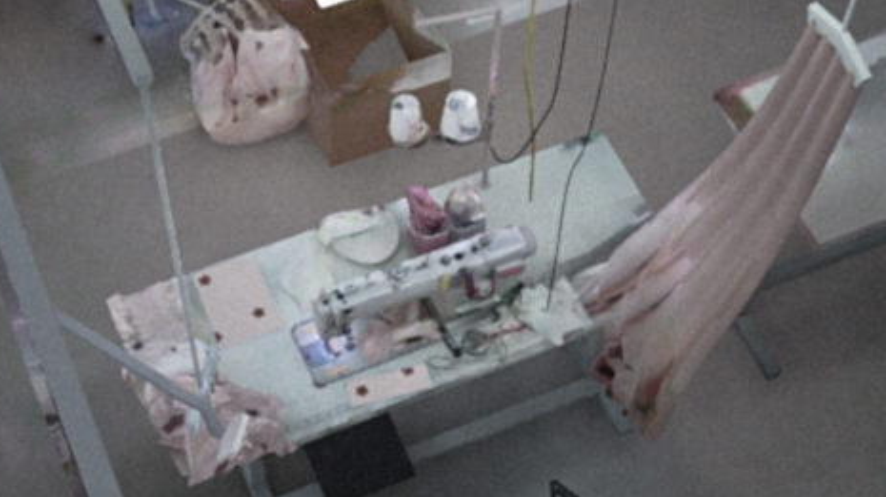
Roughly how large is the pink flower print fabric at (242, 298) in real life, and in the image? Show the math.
Physical size ≈ 16.4 cm
Edges: (205, 312), (268, 289)
Size in the image = √((268 - 205)² + (312 - 289)²) = 67 px
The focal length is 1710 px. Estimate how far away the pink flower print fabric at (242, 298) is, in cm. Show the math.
Distance from the camera = focal length · physical size / size in the image = 1710 · 16.4 / 67 = 418.6 cm
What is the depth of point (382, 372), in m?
4.10
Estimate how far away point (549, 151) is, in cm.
447.6
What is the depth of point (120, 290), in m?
5.14
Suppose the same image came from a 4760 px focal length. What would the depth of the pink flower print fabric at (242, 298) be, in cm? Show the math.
Distance from the camera = focal length · physical size / size in the image = 4760 · 16.4 / 67 = 1165.1 cm
